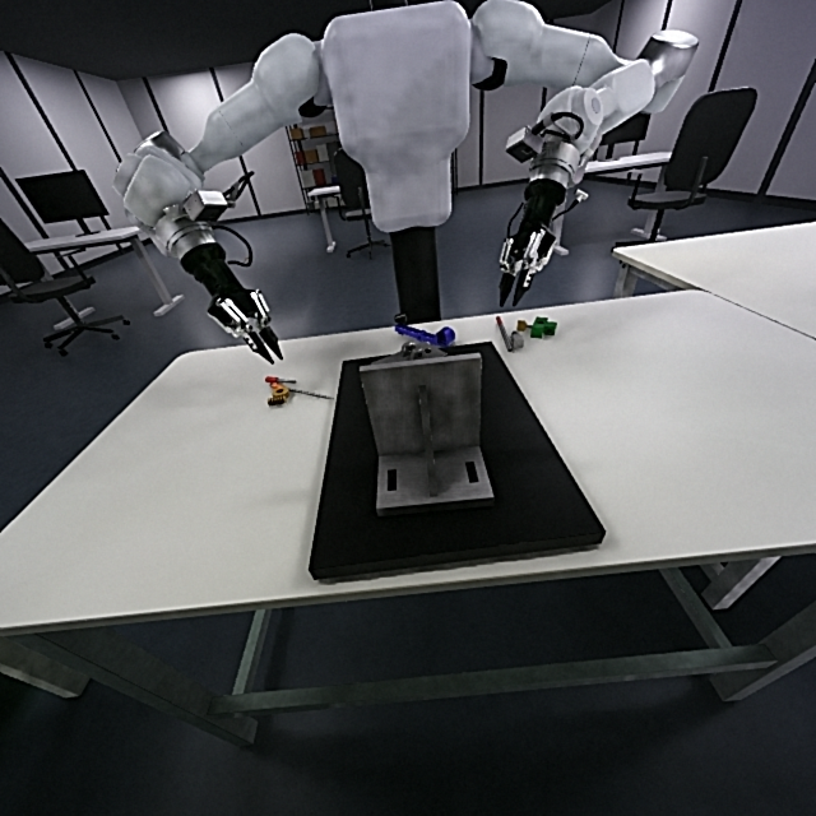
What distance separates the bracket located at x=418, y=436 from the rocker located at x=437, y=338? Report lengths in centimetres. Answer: 33
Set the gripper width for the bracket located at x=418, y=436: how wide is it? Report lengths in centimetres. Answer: 12
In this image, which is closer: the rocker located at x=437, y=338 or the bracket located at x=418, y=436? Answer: bracket
